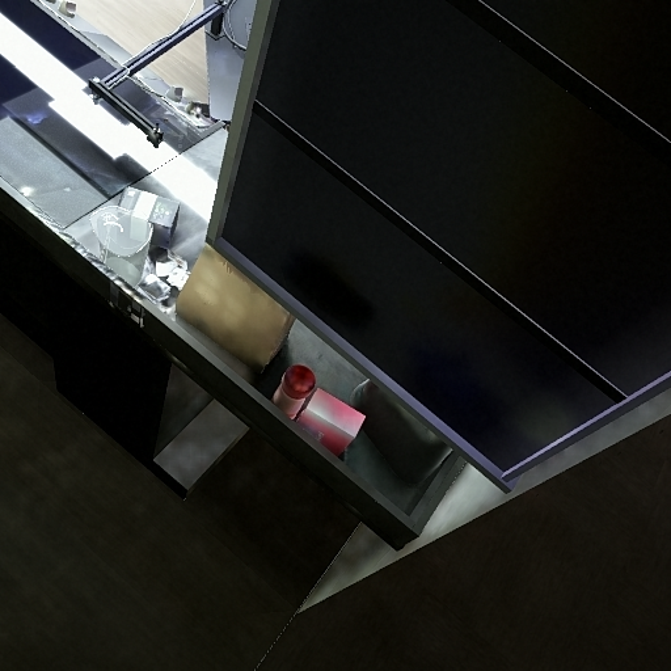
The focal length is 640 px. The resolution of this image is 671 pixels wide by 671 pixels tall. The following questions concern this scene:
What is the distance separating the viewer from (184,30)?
1.91 metres

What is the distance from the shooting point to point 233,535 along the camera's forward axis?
2.19 meters

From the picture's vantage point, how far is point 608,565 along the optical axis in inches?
101.15

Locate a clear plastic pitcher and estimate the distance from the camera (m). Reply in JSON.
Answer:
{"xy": [123, 223], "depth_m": 1.418}

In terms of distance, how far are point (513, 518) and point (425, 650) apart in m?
0.64

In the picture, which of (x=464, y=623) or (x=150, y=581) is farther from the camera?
(x=464, y=623)

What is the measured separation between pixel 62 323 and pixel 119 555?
78.1cm

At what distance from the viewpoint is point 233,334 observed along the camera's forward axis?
1.48 m

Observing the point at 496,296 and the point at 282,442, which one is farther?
the point at 282,442

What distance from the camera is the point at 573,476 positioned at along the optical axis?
2.73 m

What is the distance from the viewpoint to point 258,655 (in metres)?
2.03

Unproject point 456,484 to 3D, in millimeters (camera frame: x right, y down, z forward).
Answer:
(269, 330, 1428)

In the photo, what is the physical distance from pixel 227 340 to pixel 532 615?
165.7 cm

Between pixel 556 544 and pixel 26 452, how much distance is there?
1.99 m

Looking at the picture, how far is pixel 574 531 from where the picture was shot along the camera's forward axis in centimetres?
259.9

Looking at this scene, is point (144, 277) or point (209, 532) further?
point (209, 532)

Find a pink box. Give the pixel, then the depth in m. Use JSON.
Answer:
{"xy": [341, 421], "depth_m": 1.353}

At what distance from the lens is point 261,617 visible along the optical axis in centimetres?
208.4

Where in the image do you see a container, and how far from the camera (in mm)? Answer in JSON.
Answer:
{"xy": [292, 391], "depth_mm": 1357}

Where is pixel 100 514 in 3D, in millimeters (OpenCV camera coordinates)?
(-765, 581, 2090)
